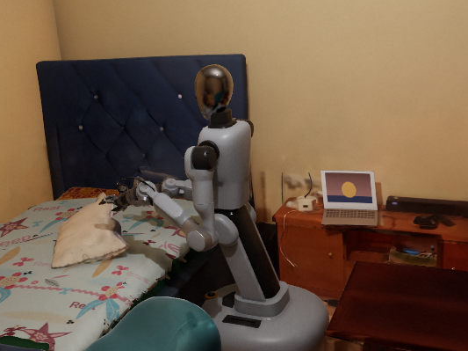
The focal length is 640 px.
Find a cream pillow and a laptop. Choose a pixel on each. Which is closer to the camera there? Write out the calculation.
Cream pillow: at (77, 238), depth: about 312.4 cm
Laptop: at (359, 185), depth: about 353.7 cm
Compare the depths: 312.4 < 353.7
Closer to the camera: cream pillow
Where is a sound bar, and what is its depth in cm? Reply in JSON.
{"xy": [454, 211], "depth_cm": 336.8}
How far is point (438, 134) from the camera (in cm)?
340.6
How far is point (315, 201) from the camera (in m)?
3.68
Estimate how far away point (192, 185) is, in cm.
272.5
